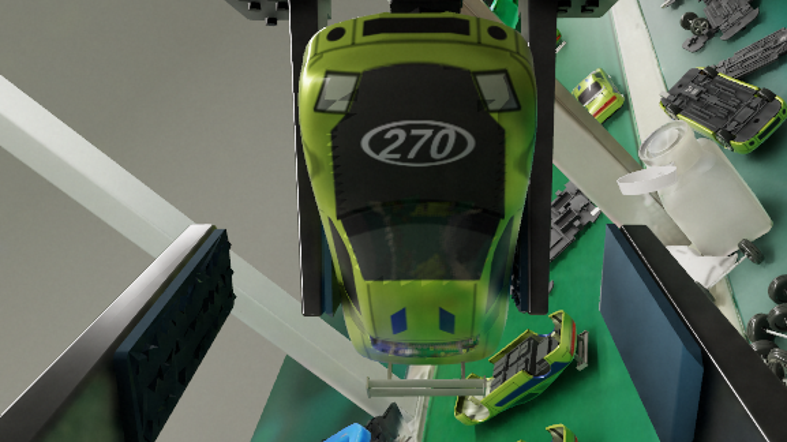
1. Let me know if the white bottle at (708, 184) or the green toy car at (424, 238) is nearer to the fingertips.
green toy car
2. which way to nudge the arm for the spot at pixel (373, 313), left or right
left
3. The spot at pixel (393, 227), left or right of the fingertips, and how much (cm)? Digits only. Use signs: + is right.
-0.7
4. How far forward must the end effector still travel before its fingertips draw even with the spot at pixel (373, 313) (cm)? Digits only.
3.4
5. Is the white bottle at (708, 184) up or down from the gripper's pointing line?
down
